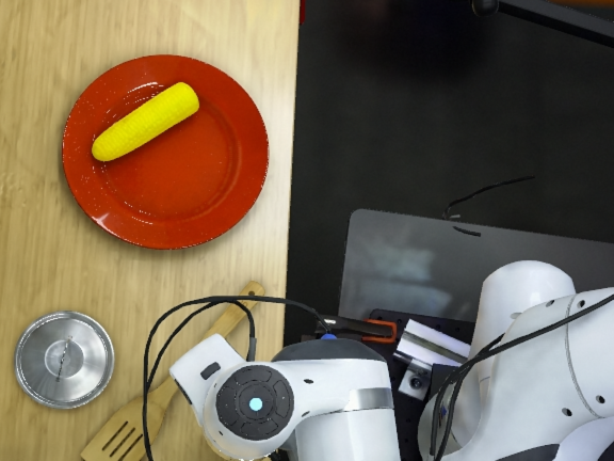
The yellow corn at pixel column 181, row 100 and the silver pot lid at pixel column 82, row 359 are 0.34 metres apart.
The silver pot lid at pixel column 82, row 359 sits 1.94 metres from the camera.
The straight-line distance between the spot at pixel column 83, row 224 and the spot at pixel column 259, row 105 is 0.27 metres.
The camera sees the yellow corn at pixel column 181, row 100 at a depth of 2.01 metres.
The spot at pixel column 243, row 351 appears at a camera distance of 1.97 metres.
The range from the camera to the spot at pixel column 360, row 417 is 1.49 metres.
Out of the spot at pixel column 103, row 47 and the spot at pixel column 231, row 359, closest to the camera is the spot at pixel column 231, row 359.
The spot at pixel column 259, row 105 has a depth from the camera of 2.07 metres.
